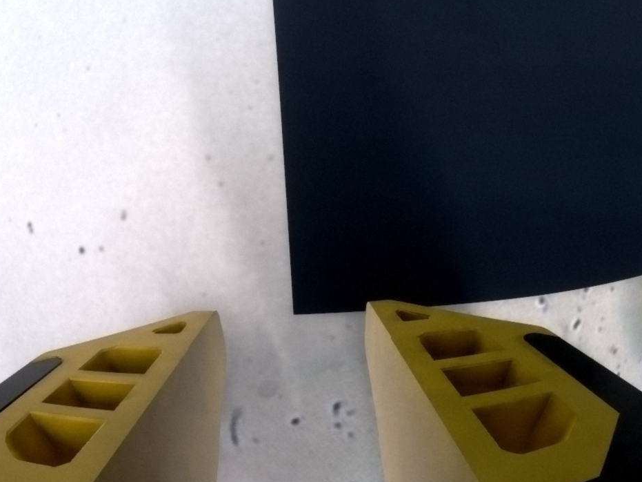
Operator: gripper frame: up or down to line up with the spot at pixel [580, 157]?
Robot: Up.
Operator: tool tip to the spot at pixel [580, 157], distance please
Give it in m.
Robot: 0.11 m.
